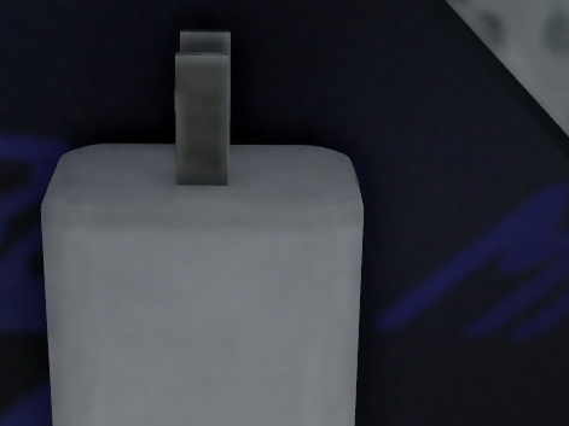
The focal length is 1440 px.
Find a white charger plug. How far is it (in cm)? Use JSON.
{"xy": [174, 293], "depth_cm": 17.4}
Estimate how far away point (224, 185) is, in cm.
17.5
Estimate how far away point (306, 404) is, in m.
0.180
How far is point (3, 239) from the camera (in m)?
0.201
